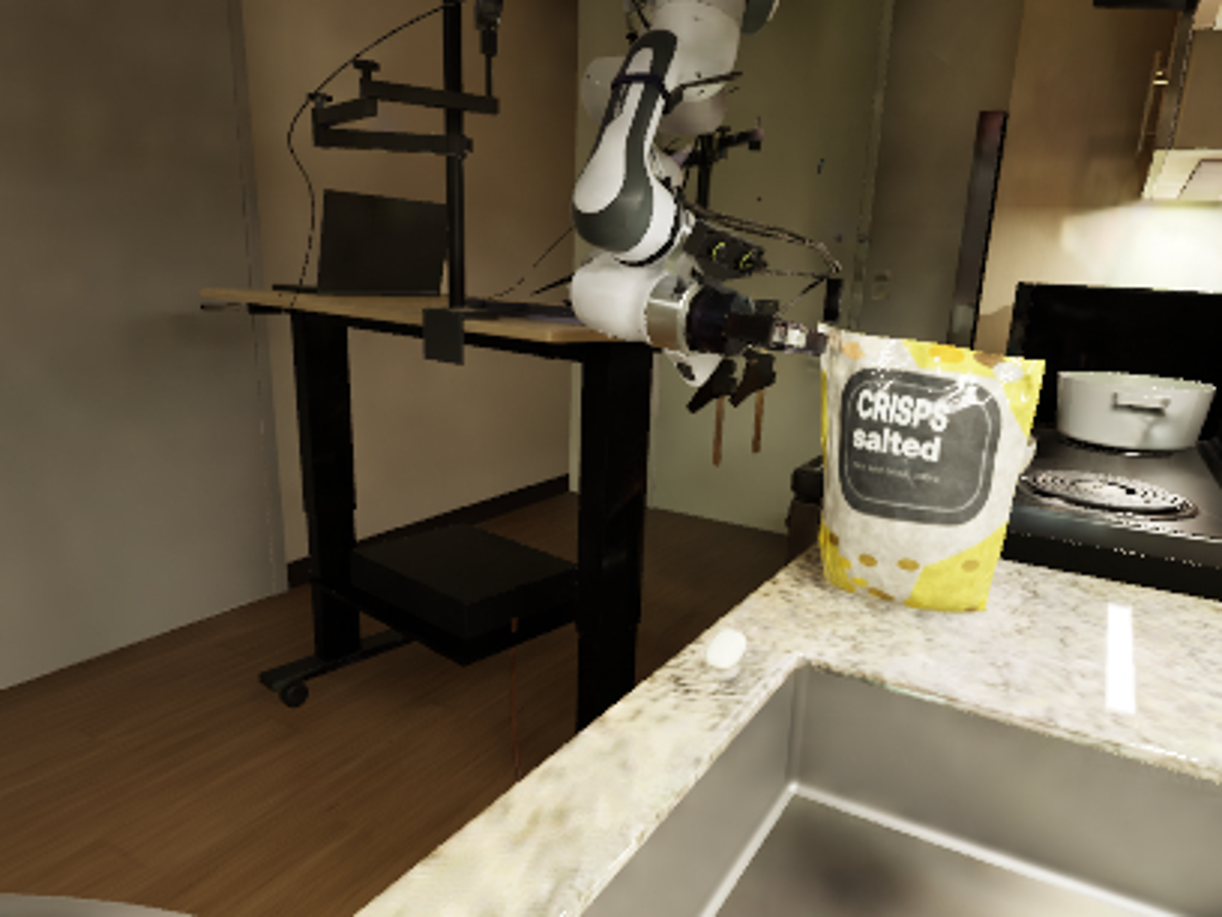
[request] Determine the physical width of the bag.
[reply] 18.9 cm.
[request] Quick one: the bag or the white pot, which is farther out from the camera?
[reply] The white pot.
